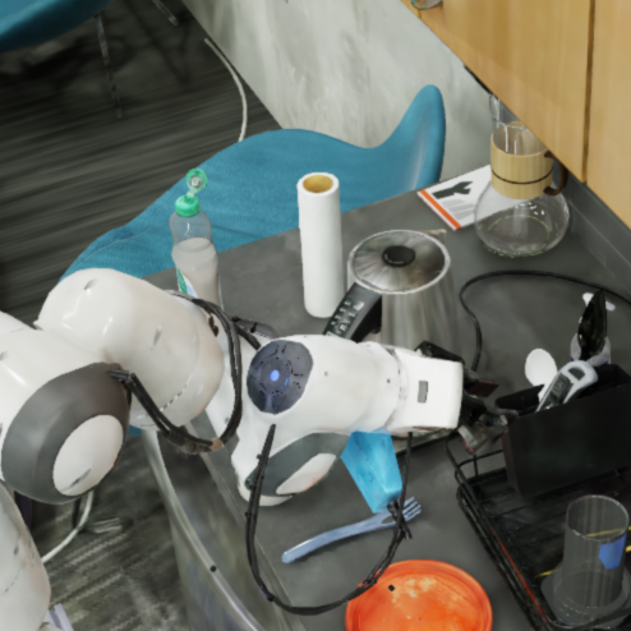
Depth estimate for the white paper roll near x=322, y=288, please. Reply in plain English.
About 2.19 m from the camera.
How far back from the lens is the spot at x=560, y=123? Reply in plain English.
About 1.58 m from the camera.
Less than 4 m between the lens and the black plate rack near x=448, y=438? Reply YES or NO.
YES
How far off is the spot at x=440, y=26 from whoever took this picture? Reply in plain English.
It's about 1.77 m away.
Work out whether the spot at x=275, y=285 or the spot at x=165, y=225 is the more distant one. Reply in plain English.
The spot at x=165, y=225 is further away.
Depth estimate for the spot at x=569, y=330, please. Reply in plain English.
The camera is 2.17 m from the spot at x=569, y=330.
